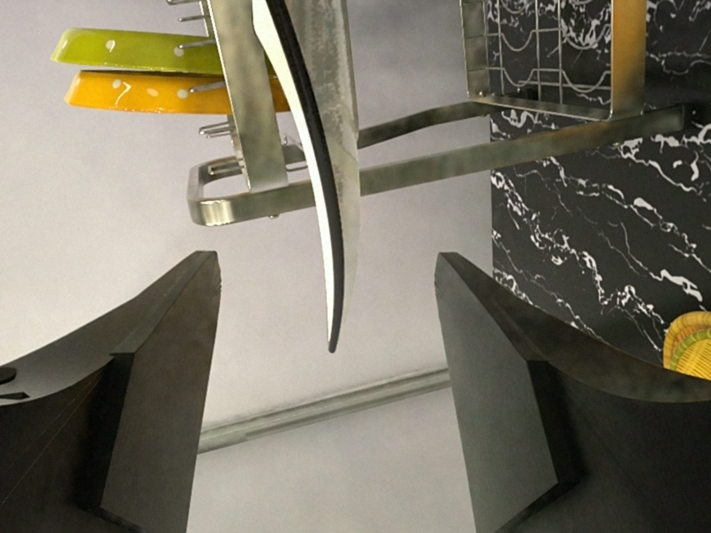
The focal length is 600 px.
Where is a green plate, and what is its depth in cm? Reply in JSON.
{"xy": [163, 45], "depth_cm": 42.8}
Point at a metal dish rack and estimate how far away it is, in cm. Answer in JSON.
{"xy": [624, 102], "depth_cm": 47.6}
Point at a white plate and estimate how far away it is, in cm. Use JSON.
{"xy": [304, 52], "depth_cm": 11.8}
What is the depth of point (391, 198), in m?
0.908
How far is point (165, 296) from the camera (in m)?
0.112
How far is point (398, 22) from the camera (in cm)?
79.8
